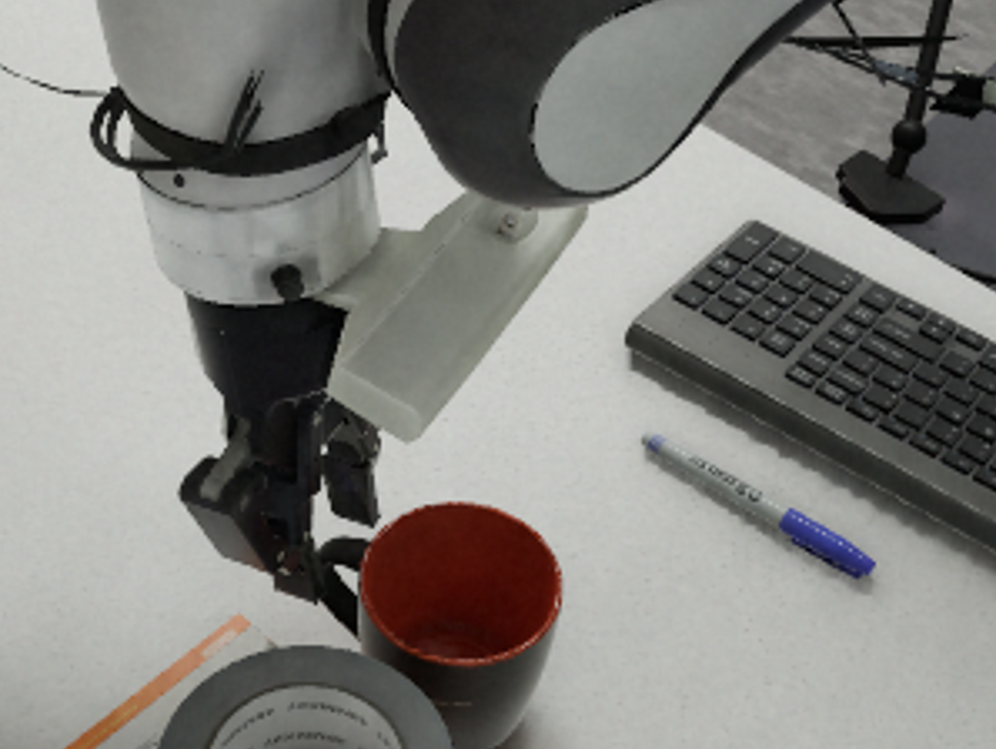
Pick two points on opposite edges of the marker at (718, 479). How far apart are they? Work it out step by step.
Actual span ≈ 8.4 cm
Edges: (642, 436), (781, 516)
Span in pixels = √((781 - 642)² + (516 - 436)²) = 160 px
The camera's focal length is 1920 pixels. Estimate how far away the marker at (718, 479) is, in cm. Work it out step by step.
Distance = focal length × actual span / span in pixels = 1920 × 8.4 / 160 = 100.8 cm
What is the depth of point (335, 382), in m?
0.676
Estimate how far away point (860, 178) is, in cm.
135.2
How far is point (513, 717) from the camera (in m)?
0.842
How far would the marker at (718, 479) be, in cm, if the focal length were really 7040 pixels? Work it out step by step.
Distance = focal length × actual span / span in pixels = 7040 × 8.4 / 160 = 369.6 cm
